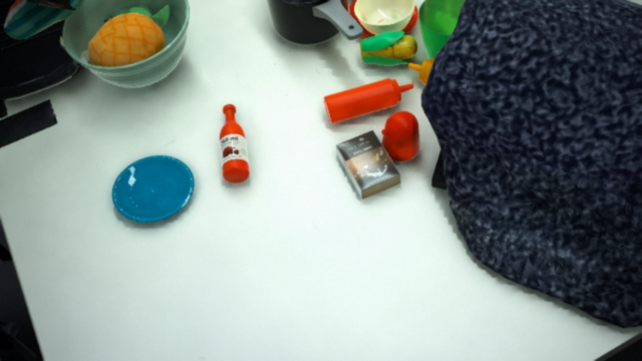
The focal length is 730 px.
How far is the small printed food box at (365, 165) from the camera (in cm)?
86.3
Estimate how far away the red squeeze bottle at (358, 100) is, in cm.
93.1
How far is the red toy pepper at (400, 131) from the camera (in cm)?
90.2
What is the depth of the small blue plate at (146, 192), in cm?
90.1
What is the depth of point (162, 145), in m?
0.933
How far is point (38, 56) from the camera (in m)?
1.047
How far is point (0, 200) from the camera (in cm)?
91.3
